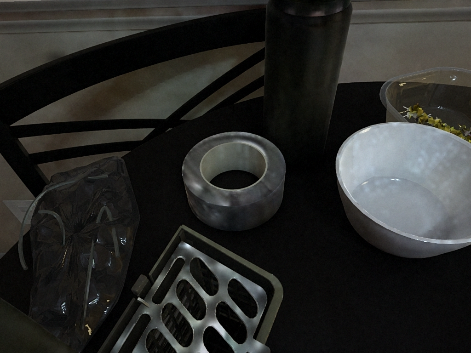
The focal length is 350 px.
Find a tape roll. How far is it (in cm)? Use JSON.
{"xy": [244, 202], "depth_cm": 37.5}
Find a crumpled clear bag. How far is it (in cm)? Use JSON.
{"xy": [97, 232], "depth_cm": 37.0}
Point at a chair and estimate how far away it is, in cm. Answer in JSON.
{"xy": [104, 57], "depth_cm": 49.8}
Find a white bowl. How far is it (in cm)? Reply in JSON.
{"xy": [377, 167], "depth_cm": 43.5}
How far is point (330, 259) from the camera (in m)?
0.381
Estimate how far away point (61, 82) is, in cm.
48.0
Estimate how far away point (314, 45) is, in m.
0.337
